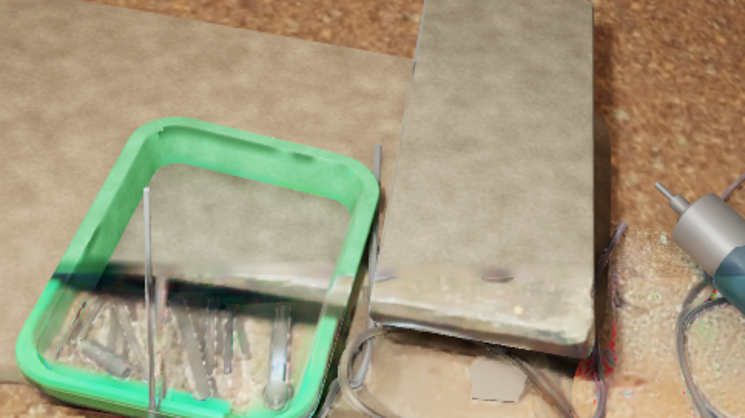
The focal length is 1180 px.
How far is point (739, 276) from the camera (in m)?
0.95
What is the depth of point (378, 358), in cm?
82.1
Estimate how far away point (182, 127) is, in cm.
89.5
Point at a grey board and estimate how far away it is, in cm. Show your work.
Pixel: (475, 121)
Opposite edges: (398, 143), (593, 179)
Apparent span = sqrt((593 - 398)^2 + (179 - 143)^2) = 198 px
Real span: about 14.5 cm
Distance = focal length * real span / apparent span = 1180 * 14.5 / 198 = 86.4 cm
